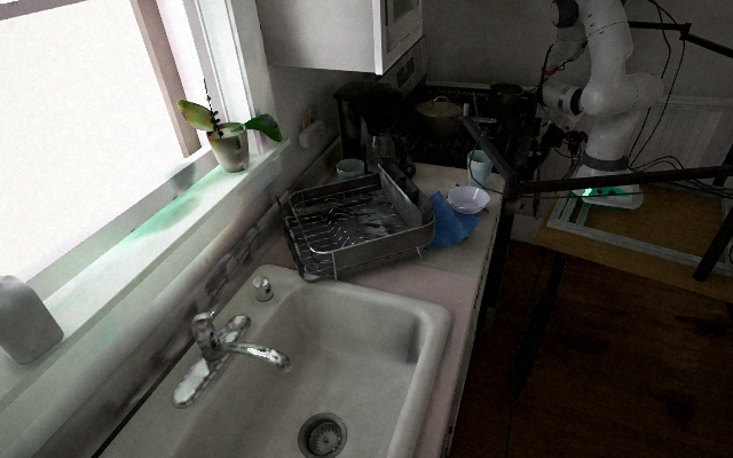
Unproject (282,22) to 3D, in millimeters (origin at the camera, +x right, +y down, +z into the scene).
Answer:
(-213, -523, 1087)

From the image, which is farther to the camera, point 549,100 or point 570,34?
point 549,100

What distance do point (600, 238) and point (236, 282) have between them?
3.591 ft

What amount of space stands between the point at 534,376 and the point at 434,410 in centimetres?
129.6

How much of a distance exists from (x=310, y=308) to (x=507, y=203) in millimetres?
899

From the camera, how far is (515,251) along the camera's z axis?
2.63 metres

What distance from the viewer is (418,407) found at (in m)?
0.85

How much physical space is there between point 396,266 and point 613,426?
4.204 feet

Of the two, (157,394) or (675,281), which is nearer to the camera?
(157,394)

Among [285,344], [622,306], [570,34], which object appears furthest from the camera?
[622,306]

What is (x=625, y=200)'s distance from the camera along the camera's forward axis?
1399mm

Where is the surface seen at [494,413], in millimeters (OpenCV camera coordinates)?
(540, 783, 1817)

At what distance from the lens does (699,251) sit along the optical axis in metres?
1.27

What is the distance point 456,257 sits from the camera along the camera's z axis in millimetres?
1215

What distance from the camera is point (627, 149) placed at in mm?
2156

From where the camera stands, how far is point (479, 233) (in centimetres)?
129.6

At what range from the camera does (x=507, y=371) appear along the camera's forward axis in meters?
1.97

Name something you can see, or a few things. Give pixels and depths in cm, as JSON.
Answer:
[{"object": "potted orchid", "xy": [229, 145], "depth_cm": 105.4}, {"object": "metal cookware", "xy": [431, 111], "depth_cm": 170.4}, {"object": "dish rack", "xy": [381, 242], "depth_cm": 111.1}, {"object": "black coffee maker", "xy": [351, 99], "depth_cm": 137.7}, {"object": "grate", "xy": [526, 140], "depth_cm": 168.9}]
